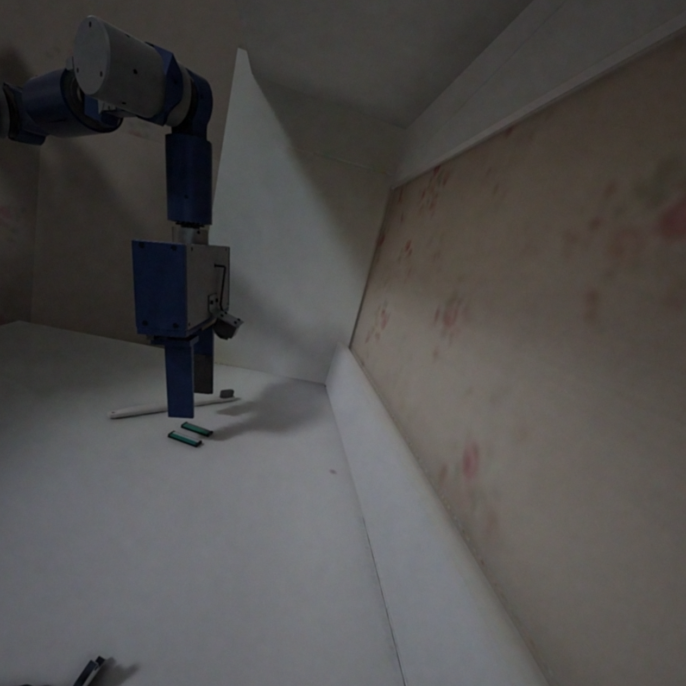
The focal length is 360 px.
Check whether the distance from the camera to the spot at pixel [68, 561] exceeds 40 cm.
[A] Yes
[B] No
B
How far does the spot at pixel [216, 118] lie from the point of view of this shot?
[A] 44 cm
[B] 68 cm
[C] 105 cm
B
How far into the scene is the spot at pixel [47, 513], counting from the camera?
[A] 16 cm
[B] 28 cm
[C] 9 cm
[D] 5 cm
B
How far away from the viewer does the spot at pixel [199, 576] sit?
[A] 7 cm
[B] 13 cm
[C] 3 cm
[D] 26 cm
D
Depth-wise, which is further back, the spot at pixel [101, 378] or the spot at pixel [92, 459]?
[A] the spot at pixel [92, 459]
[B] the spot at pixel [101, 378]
B
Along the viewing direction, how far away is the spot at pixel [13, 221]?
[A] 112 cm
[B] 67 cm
B
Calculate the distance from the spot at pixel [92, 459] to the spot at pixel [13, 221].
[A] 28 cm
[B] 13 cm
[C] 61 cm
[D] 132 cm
C
